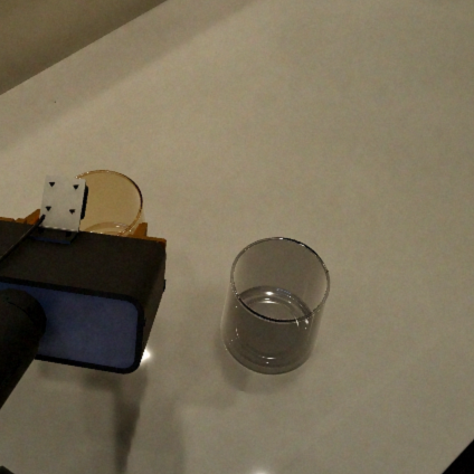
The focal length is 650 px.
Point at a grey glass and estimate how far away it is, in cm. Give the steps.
Position in the image: (259, 292)
Edge pixels: (257, 373), (290, 239)
Size in the image = sqrt((290 - 257)^2 + (373 - 239)^2) = 138 px
Real size ≈ 10.9 cm
Depth = focal length * real size / size in the image = 650 * 10.9 / 138 = 51.3 cm
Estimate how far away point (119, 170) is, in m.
0.649
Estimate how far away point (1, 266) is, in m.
0.367
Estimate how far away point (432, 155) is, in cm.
63.7
